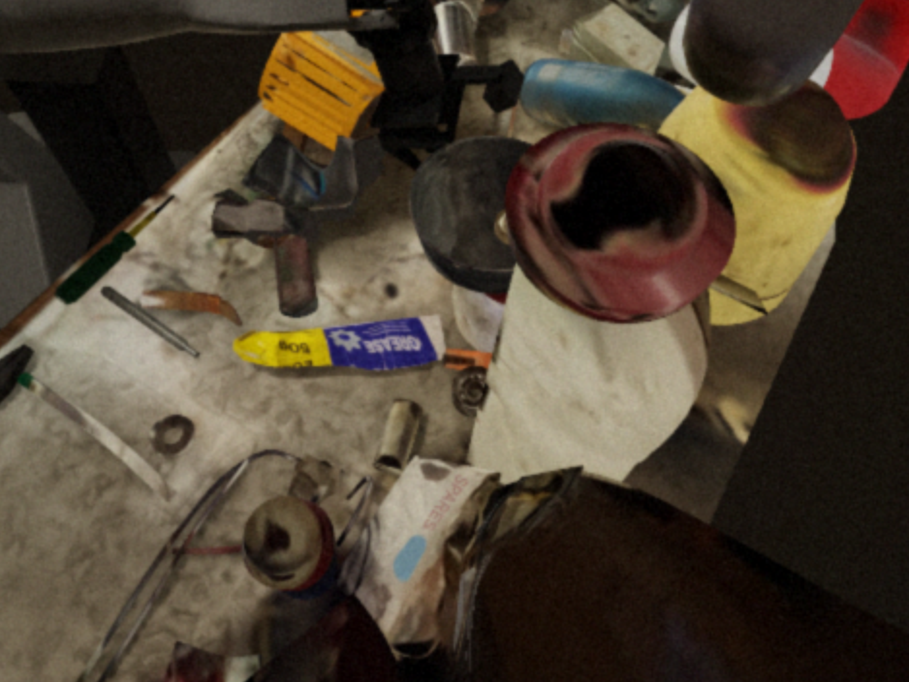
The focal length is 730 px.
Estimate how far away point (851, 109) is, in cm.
89.5
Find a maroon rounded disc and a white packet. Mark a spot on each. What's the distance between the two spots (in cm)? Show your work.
Maroon rounded disc: at (611, 216), depth: about 47.8 cm
White packet: at (411, 545), depth: about 63.5 cm
Difference in the image plane: about 29.7 cm
Depth difference = 63.5 - 47.8 = 15.7 cm
Distance = sqrt(difference in the image plane^2 + depth difference^2) = sqrt(29.7^2 + 15.7^2) = 33.6 cm
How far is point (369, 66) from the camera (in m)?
0.817
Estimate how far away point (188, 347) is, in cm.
76.6
